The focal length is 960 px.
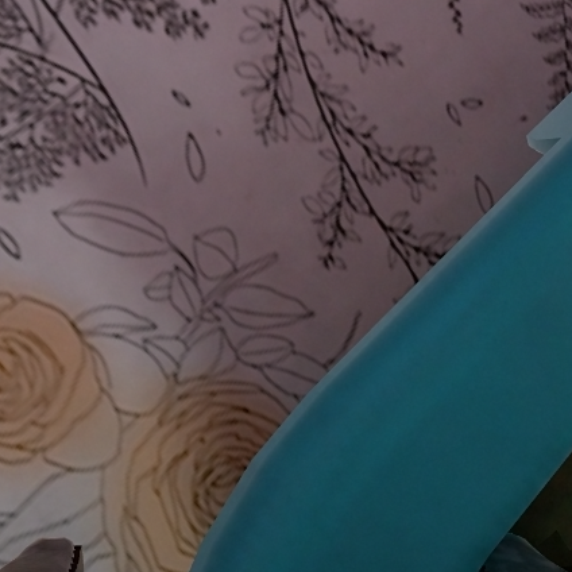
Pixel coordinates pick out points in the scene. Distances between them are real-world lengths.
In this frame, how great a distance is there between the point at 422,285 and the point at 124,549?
0.336ft

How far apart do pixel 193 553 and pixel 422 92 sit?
10.1cm

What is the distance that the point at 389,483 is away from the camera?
0.06 metres

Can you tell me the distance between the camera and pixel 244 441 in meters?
0.17

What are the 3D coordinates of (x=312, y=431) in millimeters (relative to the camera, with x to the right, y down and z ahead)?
(2, 9, 62)

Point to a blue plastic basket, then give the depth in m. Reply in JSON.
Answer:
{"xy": [565, 323], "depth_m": 0.069}

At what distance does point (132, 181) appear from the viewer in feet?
0.55

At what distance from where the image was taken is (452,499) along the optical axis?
0.207ft

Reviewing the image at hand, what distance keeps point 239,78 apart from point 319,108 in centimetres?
1.7

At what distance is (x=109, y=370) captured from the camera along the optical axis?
160 mm

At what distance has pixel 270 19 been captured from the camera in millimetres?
184

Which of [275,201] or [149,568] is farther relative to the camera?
[275,201]

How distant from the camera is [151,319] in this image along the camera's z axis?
165mm

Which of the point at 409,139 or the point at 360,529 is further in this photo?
the point at 409,139

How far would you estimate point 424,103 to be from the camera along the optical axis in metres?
0.20

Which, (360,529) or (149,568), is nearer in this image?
(360,529)

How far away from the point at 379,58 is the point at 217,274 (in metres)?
0.06

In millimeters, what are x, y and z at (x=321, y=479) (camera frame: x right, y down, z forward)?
(2, 12, 60)
